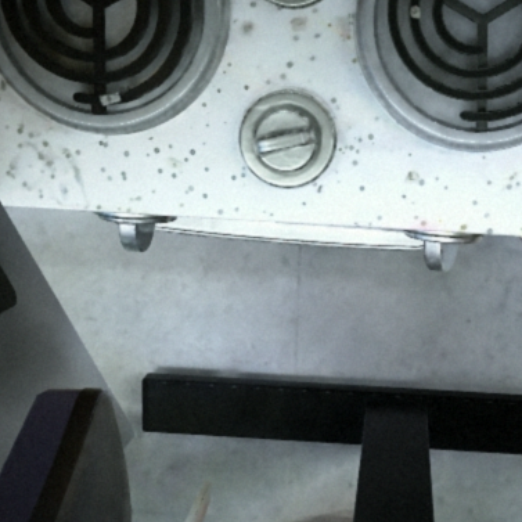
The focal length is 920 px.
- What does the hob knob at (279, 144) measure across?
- 1.3 inches.
